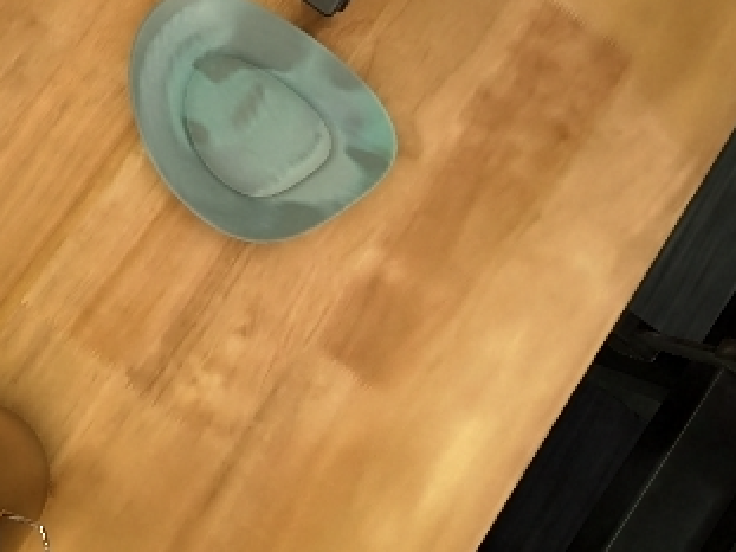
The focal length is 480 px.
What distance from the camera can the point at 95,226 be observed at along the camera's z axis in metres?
0.255

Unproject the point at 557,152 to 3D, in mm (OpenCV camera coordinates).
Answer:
(108, -82, 334)

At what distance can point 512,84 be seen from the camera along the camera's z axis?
0.324 m

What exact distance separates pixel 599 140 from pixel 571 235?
63 mm

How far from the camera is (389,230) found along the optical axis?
12.09 inches

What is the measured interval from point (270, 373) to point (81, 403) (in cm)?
11.3

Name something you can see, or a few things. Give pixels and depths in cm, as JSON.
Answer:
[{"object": "pale teal dish", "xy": [282, 155], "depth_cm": 28.2}]

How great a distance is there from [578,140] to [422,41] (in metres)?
0.116

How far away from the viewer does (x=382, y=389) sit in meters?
0.312

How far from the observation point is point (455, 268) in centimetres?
32.0

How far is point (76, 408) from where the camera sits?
0.261 m

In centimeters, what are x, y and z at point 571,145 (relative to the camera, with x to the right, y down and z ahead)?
(11.7, -8.7, 33.7)

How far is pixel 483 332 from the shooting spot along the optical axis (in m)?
0.328

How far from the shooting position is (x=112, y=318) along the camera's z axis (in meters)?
0.262
